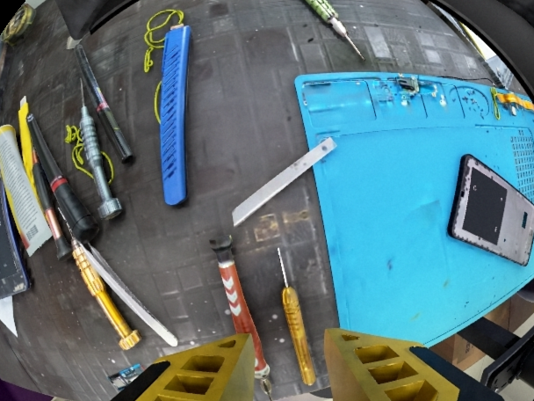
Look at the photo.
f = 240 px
For alignment with the black pen screwdriver at x=116, y=138, would you move the gripper left or right?
a. left
b. right
a.
Work out how far left or right the glue tube at x=32, y=215 is from the claw.
a. 220 mm left
b. 220 mm right
a.
From the wrist camera, does the large gold screwdriver at x=113, y=315 show up left or right of the gripper?
a. right
b. left
b.
To aim the TCP right at the black pen screwdriver at x=116, y=138, is that up or down in the image?
a. down
b. up
b.
How far must the end effector travel sideways and vertically to aim directly at the gray metal screwdriver at x=105, y=208?
a. 116 mm right and 43 mm down
b. 116 mm right and 43 mm up
c. 116 mm left and 43 mm up
d. 116 mm left and 43 mm down
c.
Where do I need to move, side to side and up and down, to be pointing at the long silver tweezers at x=102, y=268?
a. 132 mm right and 0 mm up
b. 132 mm left and 0 mm up
b.
